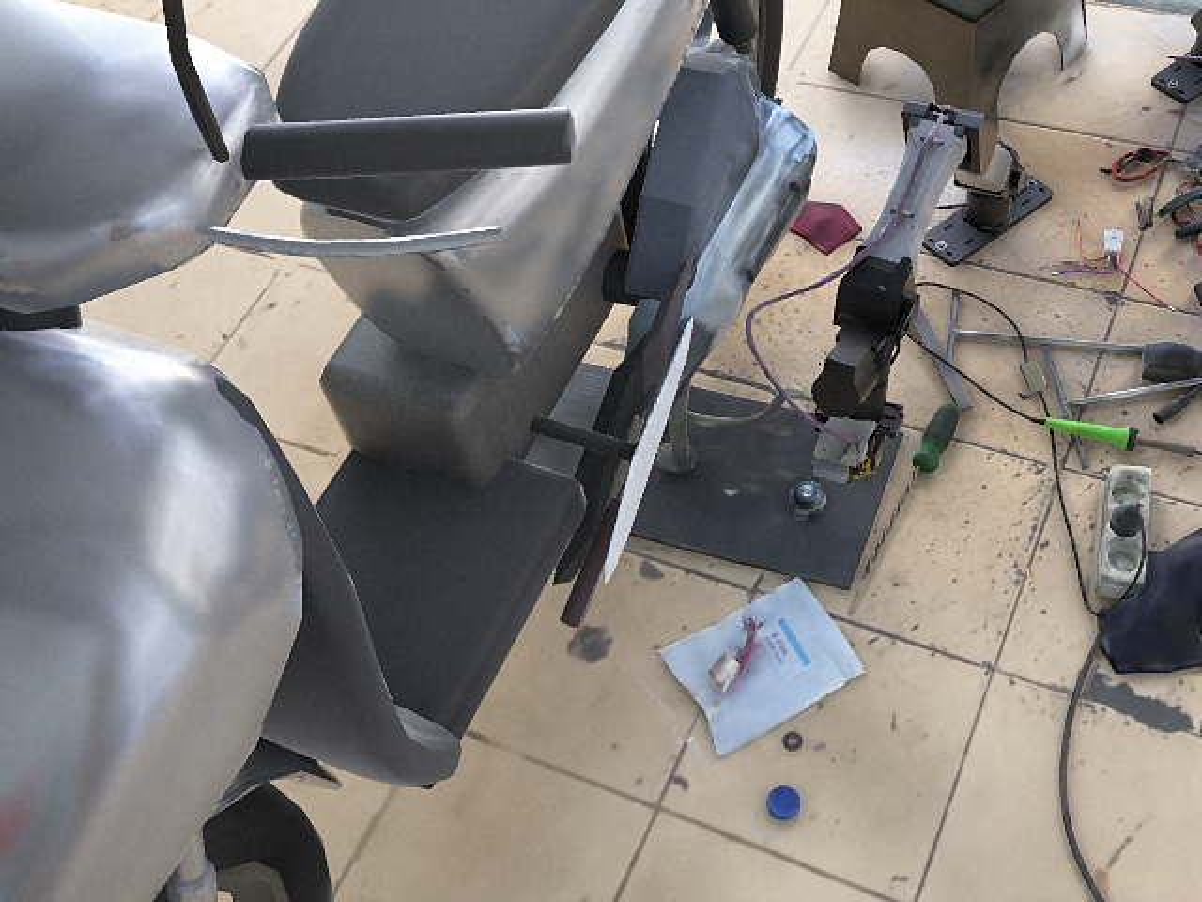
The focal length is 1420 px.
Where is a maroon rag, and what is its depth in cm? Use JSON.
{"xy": [832, 226], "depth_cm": 205.0}
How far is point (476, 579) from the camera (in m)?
1.440
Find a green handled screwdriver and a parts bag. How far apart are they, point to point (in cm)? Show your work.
Green handled screwdriver: at (949, 418), depth ~ 180.8 cm
Parts bag: at (739, 690), depth ~ 165.5 cm
Difference in the image plane ~ 42.8 cm
Depth difference = 180.8 - 165.5 = 15.3 cm
Distance = sqrt(difference in the image plane**2 + depth difference**2) = sqrt(42.8**2 + 15.3**2) = 45.5 cm
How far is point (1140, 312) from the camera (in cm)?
189.7
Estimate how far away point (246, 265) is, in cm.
220.5
